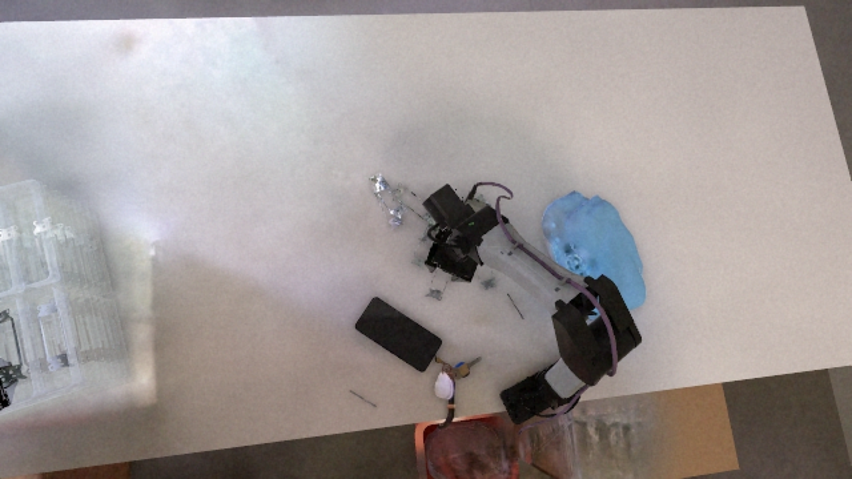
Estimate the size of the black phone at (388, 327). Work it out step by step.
Physical size ≈ 16.5 cm
Opposite edges: (363, 311), (433, 357)
Size in pixels = √((433 − 363)² + (357 − 311)²) = 84 px
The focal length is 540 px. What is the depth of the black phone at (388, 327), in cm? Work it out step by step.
Depth = focal length × physical size / size in pixels = 540 × 16.5 / 84 = 106.1 cm
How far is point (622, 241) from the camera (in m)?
1.137
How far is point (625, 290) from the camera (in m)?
1.114
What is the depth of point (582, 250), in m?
1.110
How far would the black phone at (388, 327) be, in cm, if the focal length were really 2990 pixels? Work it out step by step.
Depth = focal length × physical size / size in pixels = 2990 × 16.5 / 84 = 587.3 cm
